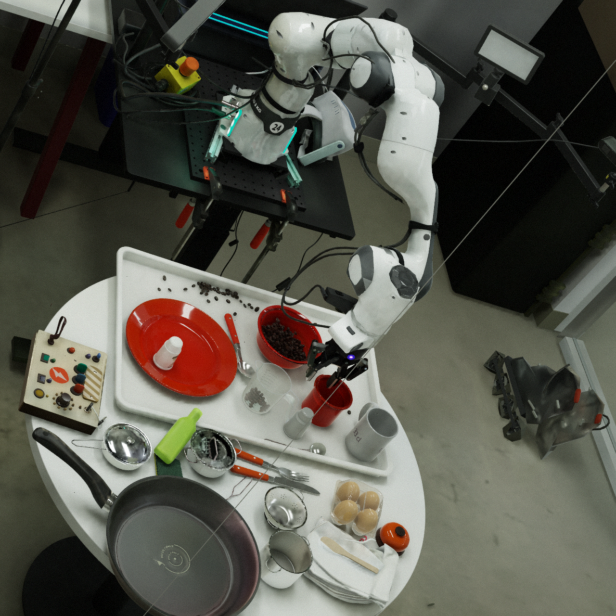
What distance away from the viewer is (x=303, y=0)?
11.121 feet

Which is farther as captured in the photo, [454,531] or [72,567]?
[454,531]

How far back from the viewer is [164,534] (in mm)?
2621

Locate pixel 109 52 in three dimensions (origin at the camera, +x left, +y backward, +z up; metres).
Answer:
(0.640, -4.500, 0.826)

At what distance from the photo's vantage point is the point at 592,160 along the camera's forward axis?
14.565ft

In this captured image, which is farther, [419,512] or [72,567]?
[72,567]

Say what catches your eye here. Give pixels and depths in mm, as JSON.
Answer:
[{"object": "red plate", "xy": [194, 374], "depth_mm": 2930}, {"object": "white folded cloth", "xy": [322, 572], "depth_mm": 2737}, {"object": "wooden toy board", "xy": [49, 388], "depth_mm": 2679}, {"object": "metal cookware", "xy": [218, 454], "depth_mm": 2773}, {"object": "grey mug", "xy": [375, 429], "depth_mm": 3052}]

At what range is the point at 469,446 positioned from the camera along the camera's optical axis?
173.51 inches

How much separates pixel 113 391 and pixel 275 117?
2.672 ft

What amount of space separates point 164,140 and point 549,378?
5.715 ft

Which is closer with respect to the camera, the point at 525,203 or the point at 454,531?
the point at 454,531

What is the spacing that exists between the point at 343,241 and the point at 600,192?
1.60m

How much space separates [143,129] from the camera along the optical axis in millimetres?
3249

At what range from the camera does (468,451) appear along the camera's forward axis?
438.7cm

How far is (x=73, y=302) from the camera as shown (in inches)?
114.16

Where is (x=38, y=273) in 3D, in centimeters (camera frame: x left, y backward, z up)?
(76.4, -394.8, 9.9)

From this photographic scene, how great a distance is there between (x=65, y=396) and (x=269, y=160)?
927 mm

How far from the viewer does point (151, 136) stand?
3248 mm
